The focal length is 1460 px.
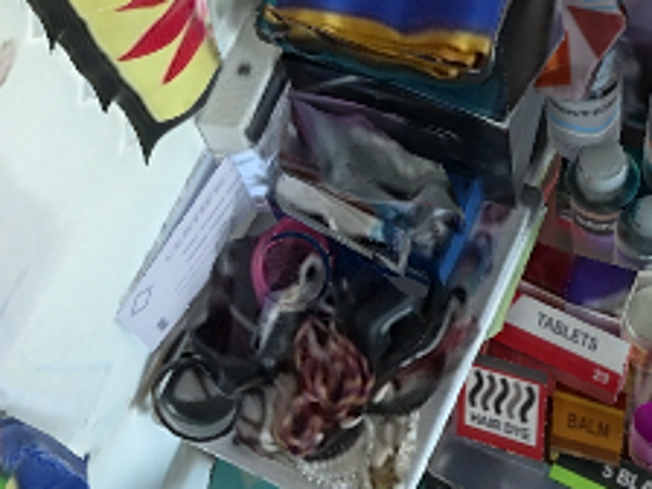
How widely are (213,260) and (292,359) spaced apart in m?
0.104

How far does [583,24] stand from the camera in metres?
1.089

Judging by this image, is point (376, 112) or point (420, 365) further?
point (420, 365)

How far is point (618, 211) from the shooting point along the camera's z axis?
121.8 centimetres

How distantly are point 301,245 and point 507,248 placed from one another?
0.160 metres

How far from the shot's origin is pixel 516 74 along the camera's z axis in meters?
0.971

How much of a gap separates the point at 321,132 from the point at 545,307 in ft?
0.899

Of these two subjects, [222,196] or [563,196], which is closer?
[222,196]

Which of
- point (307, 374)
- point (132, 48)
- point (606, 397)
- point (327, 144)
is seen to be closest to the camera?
point (132, 48)

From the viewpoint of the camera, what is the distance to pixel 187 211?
1080 mm

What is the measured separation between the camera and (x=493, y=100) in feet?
3.207

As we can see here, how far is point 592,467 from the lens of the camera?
1.254 metres

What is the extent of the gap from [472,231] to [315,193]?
0.142 m

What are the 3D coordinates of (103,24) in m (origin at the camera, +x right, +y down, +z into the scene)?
(-0.122, -0.121, 0.795)

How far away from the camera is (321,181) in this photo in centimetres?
107.0

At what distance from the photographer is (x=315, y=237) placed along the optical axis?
1.171 metres

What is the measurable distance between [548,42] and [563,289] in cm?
31.3

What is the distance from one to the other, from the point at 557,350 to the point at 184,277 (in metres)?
0.308

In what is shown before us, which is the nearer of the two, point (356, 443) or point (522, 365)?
point (356, 443)

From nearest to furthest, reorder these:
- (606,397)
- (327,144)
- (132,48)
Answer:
(132,48) → (327,144) → (606,397)

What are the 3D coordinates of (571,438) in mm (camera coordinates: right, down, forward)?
(195, 154, 1242)

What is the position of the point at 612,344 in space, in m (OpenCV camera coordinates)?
(0.224, 0.078, 1.220)

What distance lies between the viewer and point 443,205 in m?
1.075
